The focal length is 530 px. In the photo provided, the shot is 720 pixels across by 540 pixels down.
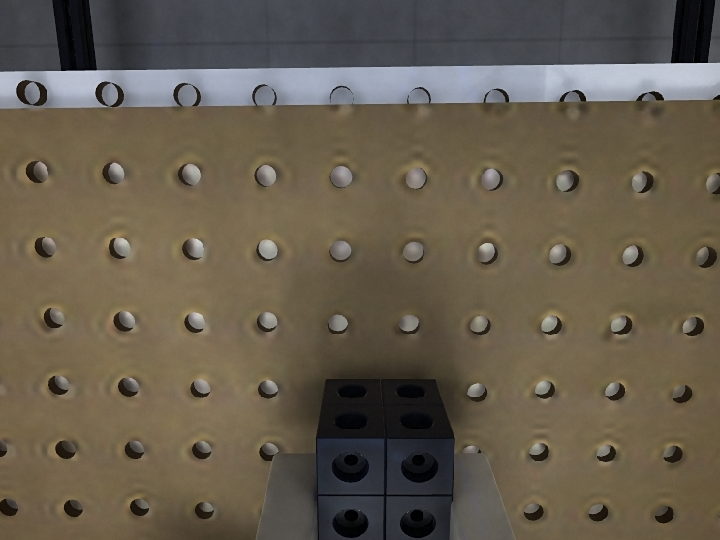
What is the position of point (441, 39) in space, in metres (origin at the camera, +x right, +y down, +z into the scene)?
(0.169, -0.479, 1.099)

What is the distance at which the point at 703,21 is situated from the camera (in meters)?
0.947

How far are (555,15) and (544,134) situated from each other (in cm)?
108.8

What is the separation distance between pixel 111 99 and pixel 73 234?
1.87 inches

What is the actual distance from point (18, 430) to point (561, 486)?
20.5cm

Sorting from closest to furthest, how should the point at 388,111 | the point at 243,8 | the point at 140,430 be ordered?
the point at 388,111, the point at 140,430, the point at 243,8

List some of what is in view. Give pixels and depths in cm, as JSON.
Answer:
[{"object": "black block", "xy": [366, 483], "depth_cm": 15.2}]

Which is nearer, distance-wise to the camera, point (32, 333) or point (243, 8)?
point (32, 333)

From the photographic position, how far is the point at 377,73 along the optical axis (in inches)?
6.88

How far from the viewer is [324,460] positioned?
0.495 feet

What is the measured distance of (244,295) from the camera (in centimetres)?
18.6

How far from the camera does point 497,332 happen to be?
0.621 feet

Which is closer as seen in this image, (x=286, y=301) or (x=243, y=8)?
(x=286, y=301)

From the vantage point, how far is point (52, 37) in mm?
1098

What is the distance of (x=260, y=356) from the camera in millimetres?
191

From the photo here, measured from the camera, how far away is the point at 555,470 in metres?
0.201

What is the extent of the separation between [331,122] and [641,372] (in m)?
0.142

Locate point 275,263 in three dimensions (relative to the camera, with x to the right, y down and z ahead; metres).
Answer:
(-0.029, -0.002, 0.184)
